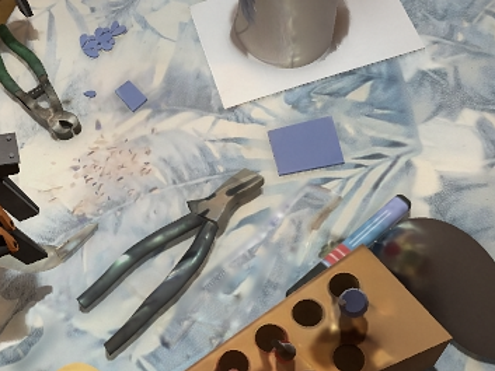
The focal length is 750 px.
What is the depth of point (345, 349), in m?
0.56
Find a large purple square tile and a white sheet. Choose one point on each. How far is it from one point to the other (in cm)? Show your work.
Large purple square tile: at (299, 147), depth: about 71.2 cm
White sheet: at (352, 41), depth: about 75.7 cm
Gap across the image: about 13.0 cm
Depth gap = 75.7 - 71.2 = 4.5 cm
Total distance = sqrt(gap across the image^2 + depth gap^2) = sqrt(13.0^2 + 4.5^2) = 13.8 cm
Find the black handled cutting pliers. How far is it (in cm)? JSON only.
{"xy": [234, 191], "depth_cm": 68.5}
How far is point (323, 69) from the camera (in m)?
0.75
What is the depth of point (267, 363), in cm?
55.1
